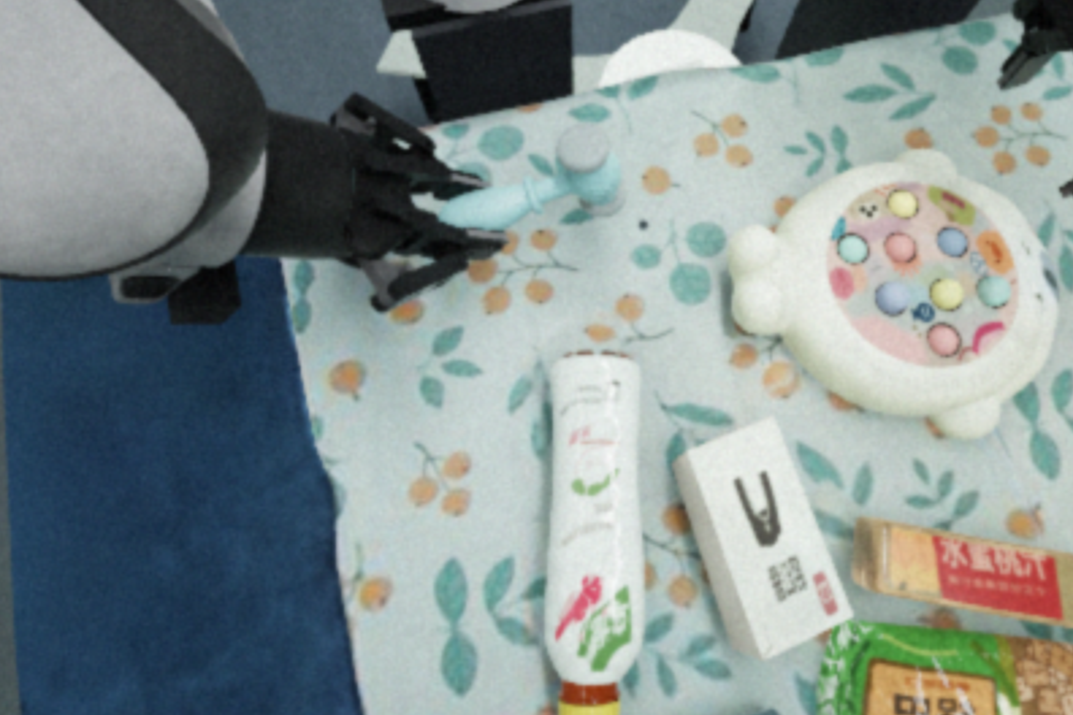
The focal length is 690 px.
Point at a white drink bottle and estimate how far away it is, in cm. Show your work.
Position in the image: (578, 626)
Opposite edges: (550, 528), (642, 528)
Size in pixels = 642 - 550 = 92 px
Actual size ≈ 5.6 cm
Distance from the camera = focal length · actual size / size in pixels = 690 · 5.6 / 92 = 42.0 cm
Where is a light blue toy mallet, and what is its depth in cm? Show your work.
Position in the image: (600, 196)
Opposite edges: (442, 208), (620, 163)
Size in pixels = √((620 - 442)² + (208 - 163)²) = 184 px
Actual size ≈ 12.0 cm
Distance from the camera = focal length · actual size / size in pixels = 690 · 12.0 / 184 = 45.0 cm
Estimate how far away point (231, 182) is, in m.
0.199
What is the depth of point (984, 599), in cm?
43.4
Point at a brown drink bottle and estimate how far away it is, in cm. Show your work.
Position in the image: (876, 551)
Opposite edges: (966, 609), (980, 536)
Size in pixels = √((980 - 966)² + (609 - 536)²) = 74 px
Actual size ≈ 4.5 cm
Distance from the camera = focal length · actual size / size in pixels = 690 · 4.5 / 74 = 42.0 cm
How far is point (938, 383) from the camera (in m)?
0.474
